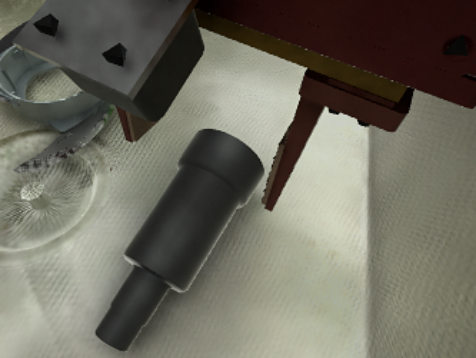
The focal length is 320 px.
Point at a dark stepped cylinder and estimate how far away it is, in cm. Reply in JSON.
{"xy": [220, 184], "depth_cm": 16.6}
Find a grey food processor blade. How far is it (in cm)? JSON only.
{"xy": [7, 65], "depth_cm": 21.1}
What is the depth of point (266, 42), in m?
0.08
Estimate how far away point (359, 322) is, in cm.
17.7
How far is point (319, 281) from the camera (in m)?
0.19
